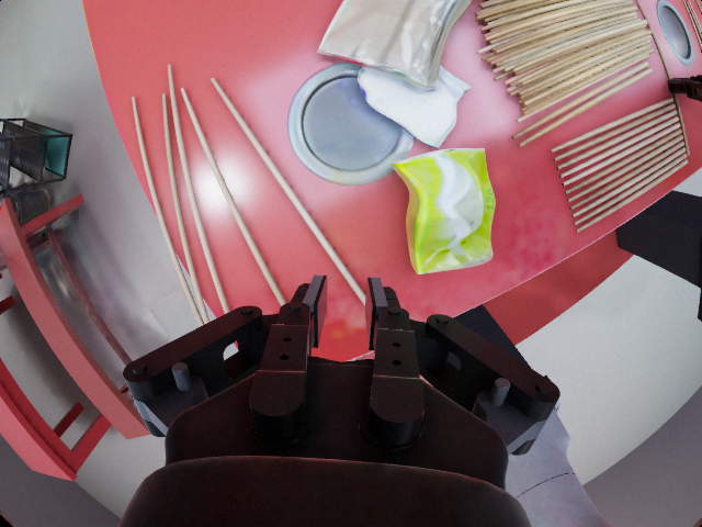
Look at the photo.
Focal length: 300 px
Seen from the camera, of the chopstick at column 351, row 278 and the green tissue packet at column 464, row 226 the further one is the chopstick.
Seen from the camera, of the spot at pixel column 47, row 296 and the spot at pixel column 400, row 142 the further one is the spot at pixel column 47, row 296.
Seen from the camera, of the white packaging at column 417, row 114 and the spot at pixel column 609, row 344 the further one is the spot at pixel column 609, row 344.
Seen from the camera, of the spot at pixel column 480, row 255 and the spot at pixel column 341, row 383 the further one is the spot at pixel column 480, row 255.
Seen from the camera, of the spot at pixel column 91, row 338 and the spot at pixel column 67, row 225 the further one is the spot at pixel column 91, row 338.
